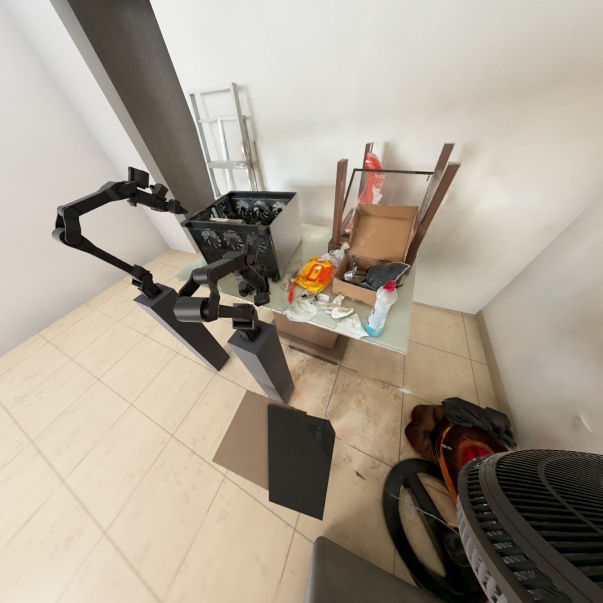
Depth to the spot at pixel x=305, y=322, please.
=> around 54.7 inches
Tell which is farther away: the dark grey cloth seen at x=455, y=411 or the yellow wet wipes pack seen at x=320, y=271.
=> the dark grey cloth
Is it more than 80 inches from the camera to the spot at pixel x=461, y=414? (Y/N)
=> N
